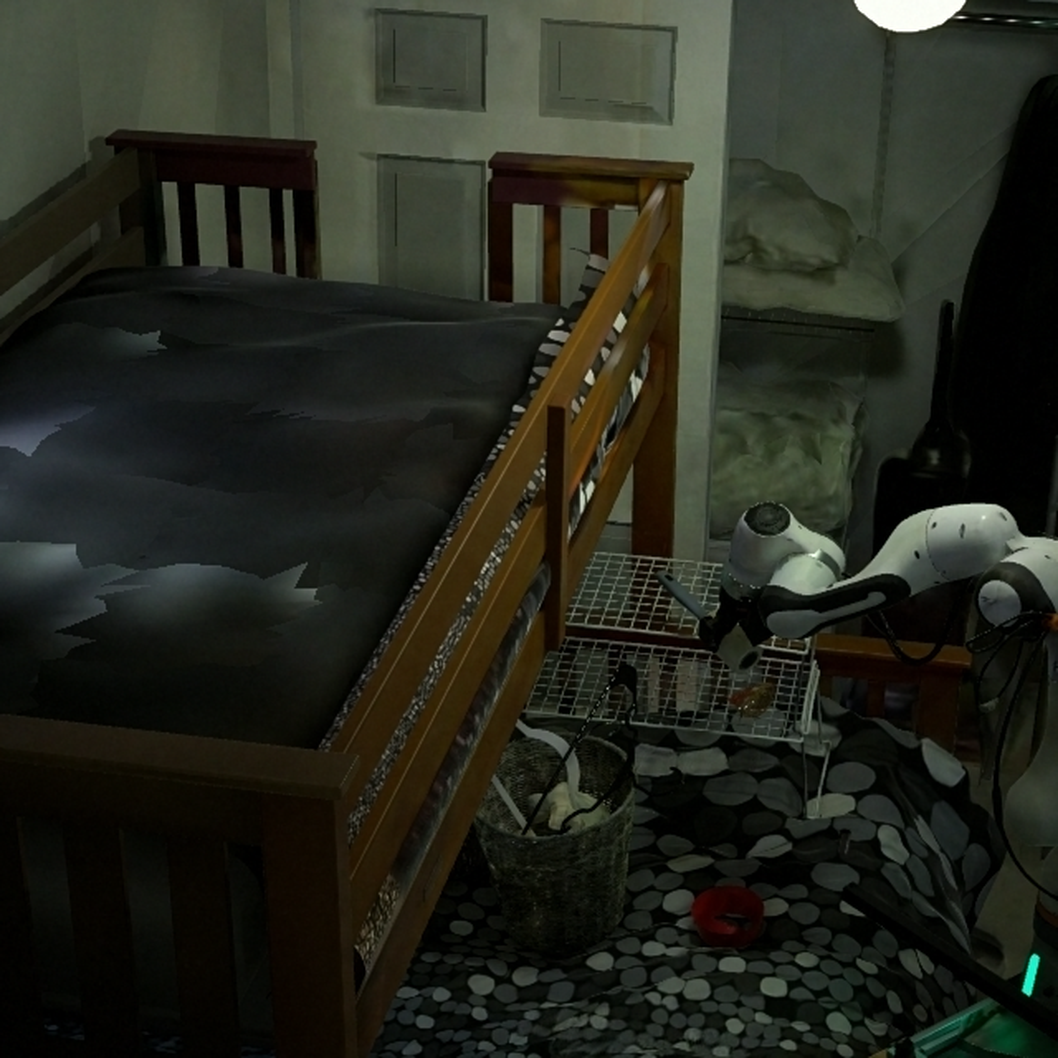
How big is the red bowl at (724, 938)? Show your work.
True size ≈ 11.4 cm
Edges: (693, 917), (763, 917)
Size in the image = 763 − 693 = 70 px
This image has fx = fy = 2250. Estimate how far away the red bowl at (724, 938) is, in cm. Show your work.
Distance = focal length × true size ÷ size in the image = 2250 × 11.4 ÷ 70 = 366.4 cm
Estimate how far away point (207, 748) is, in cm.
216.0
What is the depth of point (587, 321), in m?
3.284
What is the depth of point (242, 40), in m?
4.823
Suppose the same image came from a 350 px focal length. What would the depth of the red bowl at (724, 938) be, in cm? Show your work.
Distance = focal length × true size ÷ size in the image = 350 × 11.4 ÷ 70 = 57.0 cm
